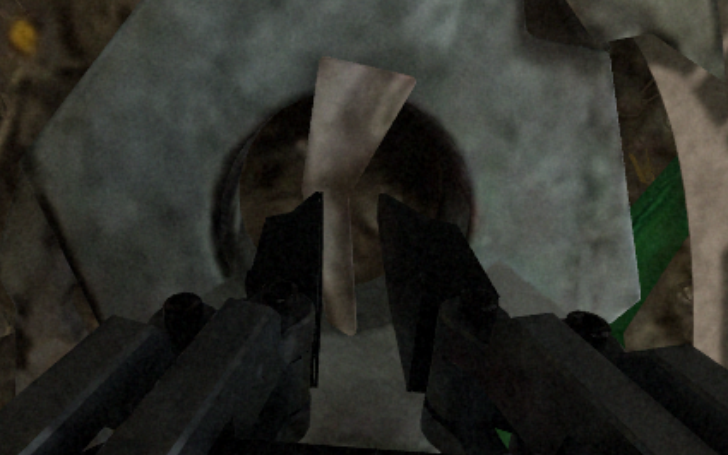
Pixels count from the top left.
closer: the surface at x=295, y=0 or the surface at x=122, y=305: surface at x=295, y=0
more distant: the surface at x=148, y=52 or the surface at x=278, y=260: surface at x=148, y=52
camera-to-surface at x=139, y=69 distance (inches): 4.6
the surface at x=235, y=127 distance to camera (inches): 4.9
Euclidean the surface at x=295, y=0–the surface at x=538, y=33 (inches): 2.5
